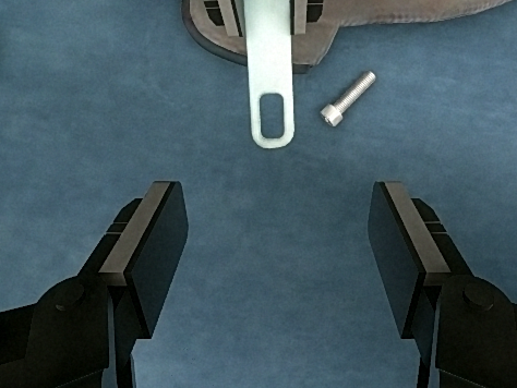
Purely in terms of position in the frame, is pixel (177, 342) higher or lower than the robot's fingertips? lower
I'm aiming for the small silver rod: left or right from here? right
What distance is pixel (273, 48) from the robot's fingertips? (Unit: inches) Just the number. 3.5
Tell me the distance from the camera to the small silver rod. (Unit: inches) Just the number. 10.4
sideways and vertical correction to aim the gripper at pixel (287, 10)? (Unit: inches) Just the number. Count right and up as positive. 0.1, 1.8
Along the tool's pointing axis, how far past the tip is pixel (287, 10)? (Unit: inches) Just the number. 3.6
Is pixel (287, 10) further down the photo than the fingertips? no
